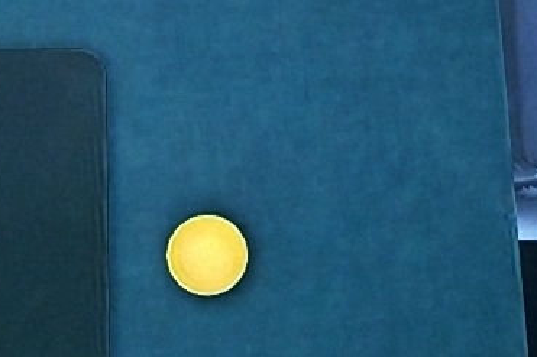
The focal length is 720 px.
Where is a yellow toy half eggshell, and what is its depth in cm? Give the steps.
Pixel: (217, 266)
Edge pixels: (166, 255), (247, 255)
Span in pixels = 247 - 166 = 81 px
Real span ≈ 4.7 cm
Depth = focal length × real span / span in pixels = 720 × 4.7 / 81 = 41.8 cm
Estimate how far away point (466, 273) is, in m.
0.433
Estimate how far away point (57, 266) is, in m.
0.433
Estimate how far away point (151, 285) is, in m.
0.435
